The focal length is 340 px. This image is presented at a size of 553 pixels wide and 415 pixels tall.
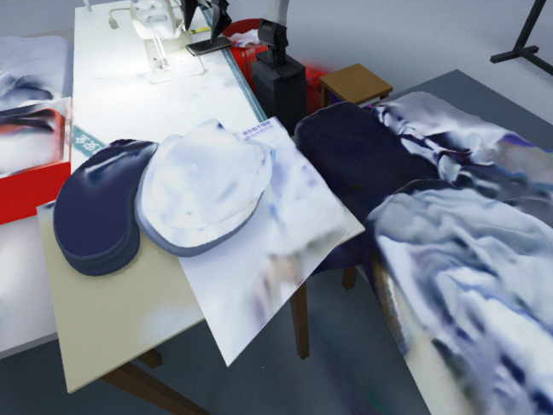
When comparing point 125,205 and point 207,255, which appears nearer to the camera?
point 207,255

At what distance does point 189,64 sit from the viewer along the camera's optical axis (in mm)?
1278

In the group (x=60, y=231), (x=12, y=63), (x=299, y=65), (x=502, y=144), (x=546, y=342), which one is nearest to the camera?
(x=546, y=342)

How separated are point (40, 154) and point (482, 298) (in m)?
1.182

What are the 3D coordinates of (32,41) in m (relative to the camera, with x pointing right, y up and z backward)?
(-0.985, 0.676, -1.529)

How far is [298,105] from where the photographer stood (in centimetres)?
132.0

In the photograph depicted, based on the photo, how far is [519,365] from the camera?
584 millimetres

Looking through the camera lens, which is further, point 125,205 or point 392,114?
point 392,114

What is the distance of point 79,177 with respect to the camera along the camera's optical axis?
2.829 ft

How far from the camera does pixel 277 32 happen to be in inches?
43.80

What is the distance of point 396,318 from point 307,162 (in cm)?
44.2

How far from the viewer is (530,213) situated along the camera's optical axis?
872mm

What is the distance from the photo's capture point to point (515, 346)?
596 millimetres

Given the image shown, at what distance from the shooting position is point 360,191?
988 mm

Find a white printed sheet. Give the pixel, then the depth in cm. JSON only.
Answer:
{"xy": [247, 273], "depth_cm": 70.0}

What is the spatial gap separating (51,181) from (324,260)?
790 millimetres

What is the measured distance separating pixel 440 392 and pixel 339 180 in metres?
0.598

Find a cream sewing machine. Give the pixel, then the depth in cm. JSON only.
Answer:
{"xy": [148, 16], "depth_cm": 109.3}

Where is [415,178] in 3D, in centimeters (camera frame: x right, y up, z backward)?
(42.8, 9.0, -100.7)
